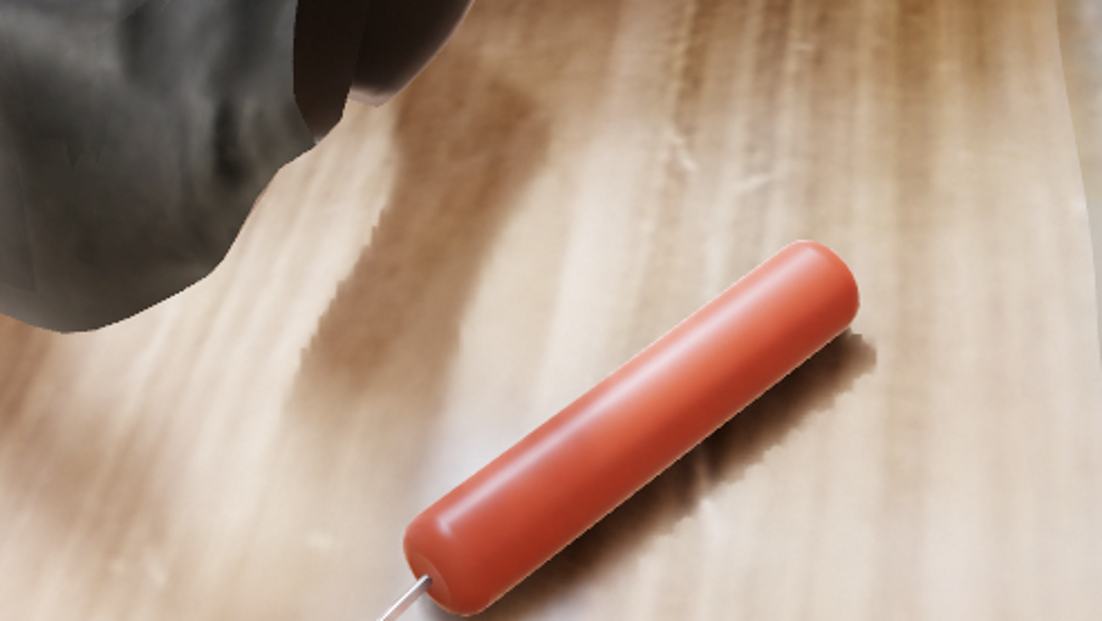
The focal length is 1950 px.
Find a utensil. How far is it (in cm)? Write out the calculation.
Pixel: (807, 310)
Edge pixels: (540, 424), (606, 515)
Size in pixels = sqrt((606 - 540)^2 + (515 - 424)^2) = 112 px
Actual size: about 1.4 cm
Depth = focal length * actual size / size in pixels = 1950 * 1.4 / 112 = 24.4 cm
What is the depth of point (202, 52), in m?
0.21
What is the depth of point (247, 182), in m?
0.21
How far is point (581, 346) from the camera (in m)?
0.27
